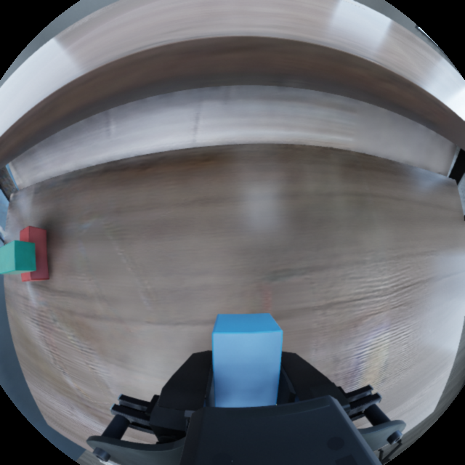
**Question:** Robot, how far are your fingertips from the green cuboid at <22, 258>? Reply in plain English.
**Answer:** It's 21.6 cm.

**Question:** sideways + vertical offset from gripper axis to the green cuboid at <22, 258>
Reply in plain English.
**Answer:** Shift 21.0 cm left and 4.6 cm up.

